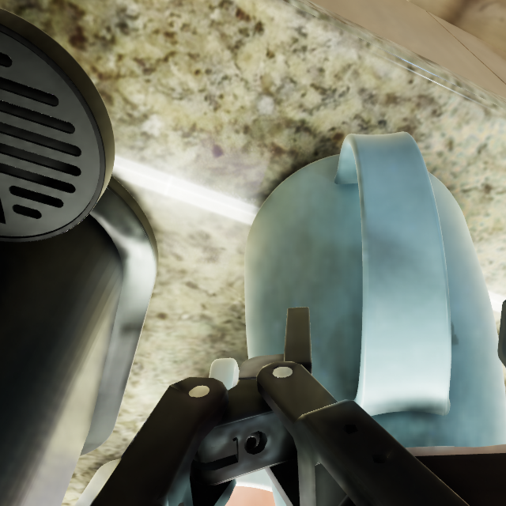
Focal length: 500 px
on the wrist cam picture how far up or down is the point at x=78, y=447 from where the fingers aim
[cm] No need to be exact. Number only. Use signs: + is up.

-15

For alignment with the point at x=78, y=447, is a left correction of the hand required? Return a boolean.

true

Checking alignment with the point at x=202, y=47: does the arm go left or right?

left

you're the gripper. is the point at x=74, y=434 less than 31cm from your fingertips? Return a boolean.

true

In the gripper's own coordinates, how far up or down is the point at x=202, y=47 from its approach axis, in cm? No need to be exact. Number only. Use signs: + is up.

9

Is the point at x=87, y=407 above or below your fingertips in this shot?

below

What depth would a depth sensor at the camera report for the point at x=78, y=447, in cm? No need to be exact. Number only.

33

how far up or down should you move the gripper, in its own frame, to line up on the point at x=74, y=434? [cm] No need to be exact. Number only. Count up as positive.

-11

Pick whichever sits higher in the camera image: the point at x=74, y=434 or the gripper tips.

the gripper tips

